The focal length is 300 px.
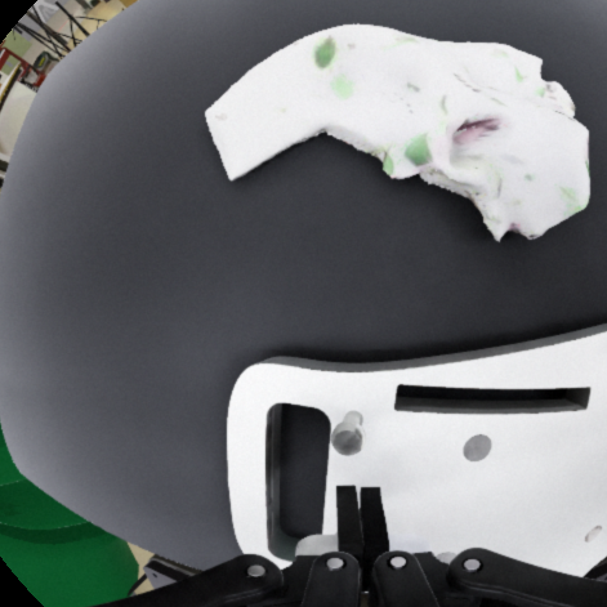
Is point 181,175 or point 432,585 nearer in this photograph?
point 432,585

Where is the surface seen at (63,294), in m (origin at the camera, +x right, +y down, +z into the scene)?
(-0.206, -0.007, 0.196)

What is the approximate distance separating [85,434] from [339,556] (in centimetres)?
23.8

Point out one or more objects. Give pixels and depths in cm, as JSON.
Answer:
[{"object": "white cloth", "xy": [414, 93], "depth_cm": 10.2}]

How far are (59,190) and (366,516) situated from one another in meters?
0.345

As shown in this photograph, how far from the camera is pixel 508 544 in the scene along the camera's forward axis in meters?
0.088

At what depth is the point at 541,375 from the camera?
0.301 feet

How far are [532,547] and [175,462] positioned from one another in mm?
215

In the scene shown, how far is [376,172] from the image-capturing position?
0.134 m

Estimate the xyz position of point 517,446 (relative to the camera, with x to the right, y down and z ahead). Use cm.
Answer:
(8.9, 6.3, 9.3)

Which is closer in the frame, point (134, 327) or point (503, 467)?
point (503, 467)

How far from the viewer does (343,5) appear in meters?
0.145

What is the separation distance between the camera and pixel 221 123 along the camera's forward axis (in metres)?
0.136

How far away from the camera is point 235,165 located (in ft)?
0.474

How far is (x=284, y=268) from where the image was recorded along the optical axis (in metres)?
0.144

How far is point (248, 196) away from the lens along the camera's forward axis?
0.152 meters

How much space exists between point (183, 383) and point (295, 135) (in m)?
0.147

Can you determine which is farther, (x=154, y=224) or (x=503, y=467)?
(x=154, y=224)
